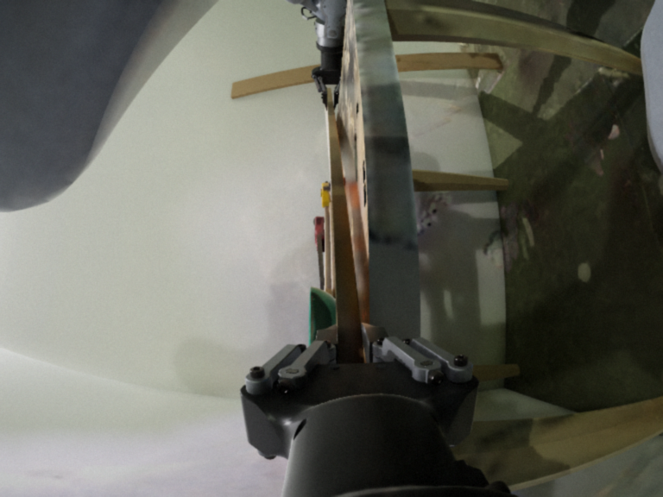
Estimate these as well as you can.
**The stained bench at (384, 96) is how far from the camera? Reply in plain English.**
The camera is 0.294 m from the stained bench at (384, 96).

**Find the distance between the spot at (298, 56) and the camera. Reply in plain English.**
Somewhere near 1.239 m.

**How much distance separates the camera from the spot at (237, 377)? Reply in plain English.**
Estimated at 0.977 m.

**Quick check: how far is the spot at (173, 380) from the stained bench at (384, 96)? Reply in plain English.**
Straight line: 1.082 m.

